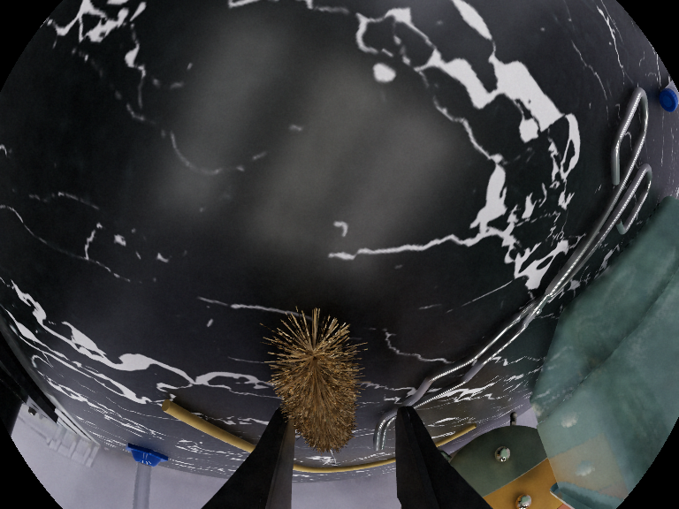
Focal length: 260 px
Q: how far point x=383, y=294 from the tan tube seen at x=196, y=421
A: Approximately 4.9 inches
Q: Which is farther from the spot the photo was taken from, point x=429, y=46 or the brown test tube brush seen at x=323, y=392?
A: The brown test tube brush seen at x=323, y=392
Q: Depth reading at the tan tube seen at x=196, y=421?
A: Approximately 4.2 inches
Q: Distance of point x=152, y=338 from the lens?
A: Approximately 2.8 inches
Q: Can you tell how far point x=230, y=391 is from the camera?
A: Approximately 3.8 inches
